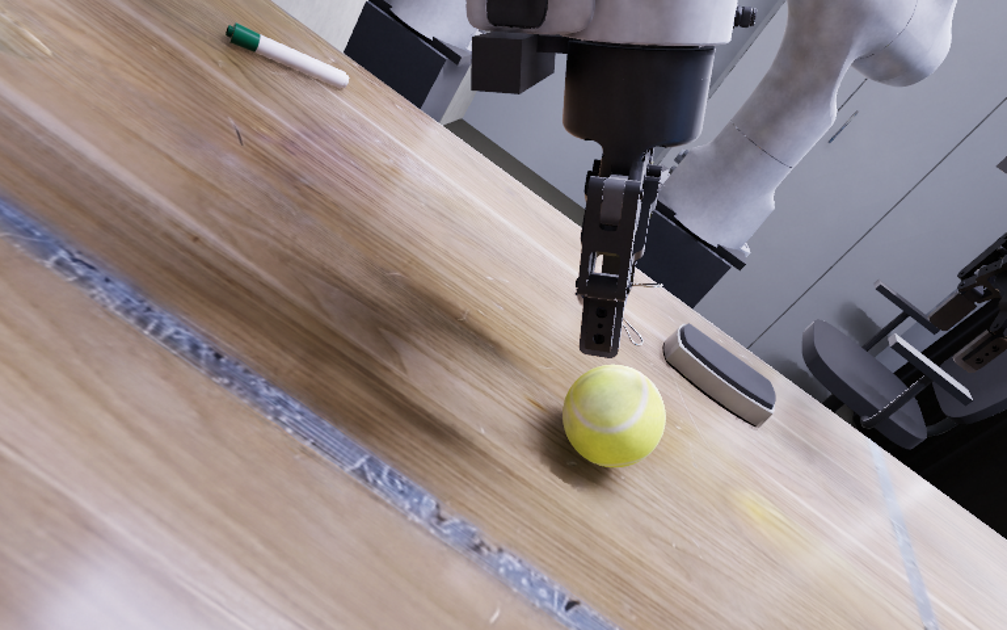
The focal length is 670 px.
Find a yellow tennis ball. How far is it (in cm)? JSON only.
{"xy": [618, 421], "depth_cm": 40.4}
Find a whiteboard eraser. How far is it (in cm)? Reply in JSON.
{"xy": [748, 397], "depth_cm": 60.0}
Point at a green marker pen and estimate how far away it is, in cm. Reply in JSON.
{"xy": [283, 54], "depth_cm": 62.5}
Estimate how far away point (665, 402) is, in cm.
56.0
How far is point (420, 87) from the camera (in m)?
0.972
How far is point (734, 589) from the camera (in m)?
0.429
